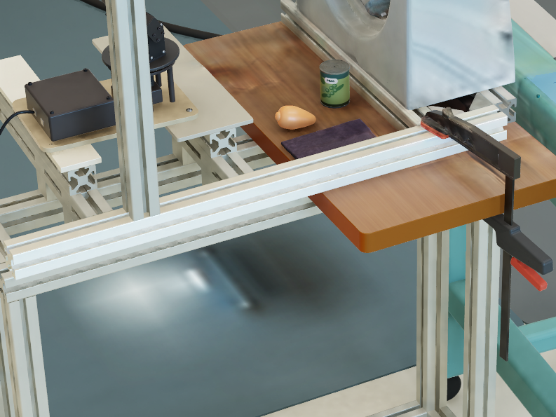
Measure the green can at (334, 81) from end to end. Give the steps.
Actual size ≈ 7.0 cm
Edges: (334, 59), (334, 108)
Size in pixels = 108 - 59 = 49 px
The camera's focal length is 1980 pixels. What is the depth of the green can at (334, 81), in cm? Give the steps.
Distance = focal length * actual size / size in pixels = 1980 * 7.0 / 49 = 282.9 cm
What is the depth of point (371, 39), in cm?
281.1
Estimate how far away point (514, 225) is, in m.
2.64
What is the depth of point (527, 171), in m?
2.69
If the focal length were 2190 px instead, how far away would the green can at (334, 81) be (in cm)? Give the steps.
Distance = focal length * actual size / size in pixels = 2190 * 7.0 / 49 = 312.9 cm
